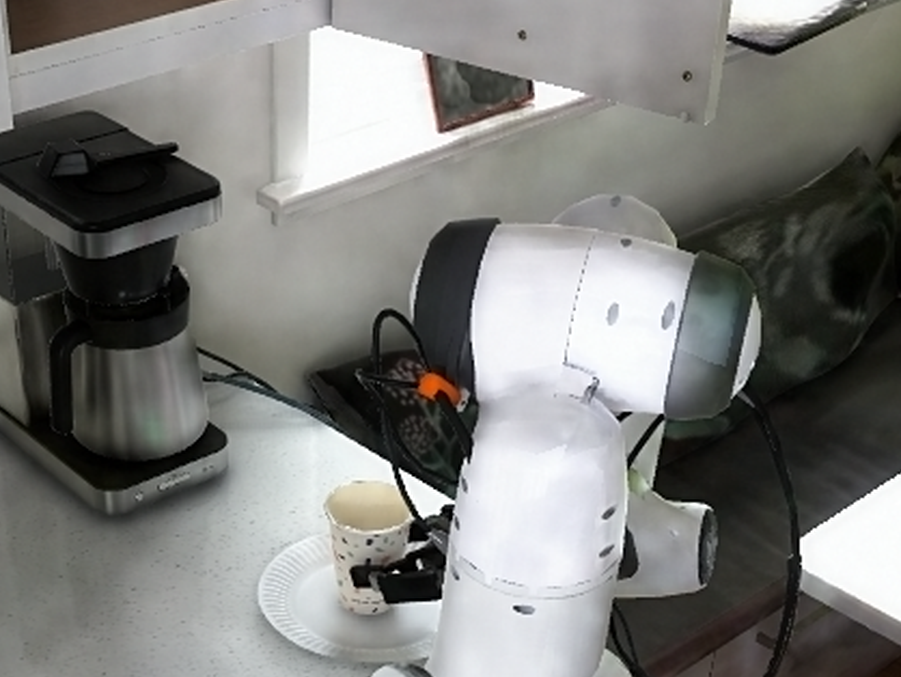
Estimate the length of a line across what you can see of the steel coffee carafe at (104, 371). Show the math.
Real span ≈ 16.5 cm
Edges: (49, 380), (198, 356)
Span in pixels = √((198 − 49)² + (380 − 356)²) = 151 px
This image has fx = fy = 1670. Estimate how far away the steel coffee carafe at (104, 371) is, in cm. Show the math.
Distance = focal length × real span / span in pixels = 1670 × 16.5 / 151 = 182.5 cm
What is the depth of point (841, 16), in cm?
258.4
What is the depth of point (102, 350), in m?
1.739
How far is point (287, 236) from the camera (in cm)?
216.6
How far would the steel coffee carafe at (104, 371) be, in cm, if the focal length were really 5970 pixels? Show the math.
Distance = focal length × real span / span in pixels = 5970 × 16.5 / 151 = 652.4 cm
